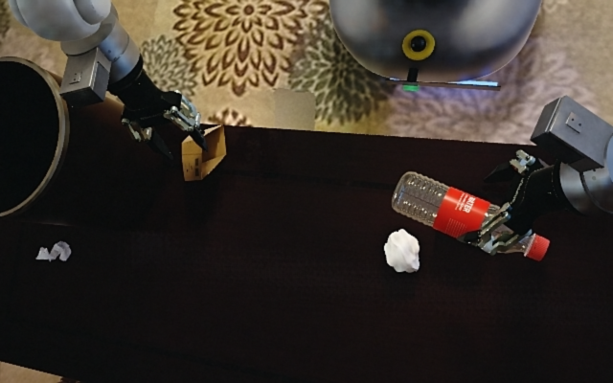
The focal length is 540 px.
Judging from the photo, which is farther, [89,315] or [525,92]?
[525,92]

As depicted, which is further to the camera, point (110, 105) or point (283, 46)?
point (283, 46)

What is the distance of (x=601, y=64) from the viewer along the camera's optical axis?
1491mm

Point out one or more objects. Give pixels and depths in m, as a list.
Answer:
- crumpled wrapper [67, 250]: 0.949 m
- crumpled white paper [401, 258]: 0.744 m

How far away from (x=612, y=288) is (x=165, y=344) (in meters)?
0.663

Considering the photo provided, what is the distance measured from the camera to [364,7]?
1424 mm

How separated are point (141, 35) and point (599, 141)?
5.899 feet

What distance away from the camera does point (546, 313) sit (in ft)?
2.359

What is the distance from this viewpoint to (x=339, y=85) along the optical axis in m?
1.713

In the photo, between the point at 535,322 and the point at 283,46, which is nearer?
the point at 535,322

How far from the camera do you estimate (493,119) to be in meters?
1.559

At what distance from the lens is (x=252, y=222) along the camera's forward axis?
0.861m

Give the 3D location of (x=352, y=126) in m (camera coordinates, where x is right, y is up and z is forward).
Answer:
(0.145, 0.201, 1.683)

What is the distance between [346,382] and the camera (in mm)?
787

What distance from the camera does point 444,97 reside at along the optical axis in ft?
5.279

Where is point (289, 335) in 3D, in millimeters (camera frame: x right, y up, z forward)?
(-25, -219, 820)

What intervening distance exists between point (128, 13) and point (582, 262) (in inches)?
70.85

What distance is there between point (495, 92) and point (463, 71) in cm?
20.1
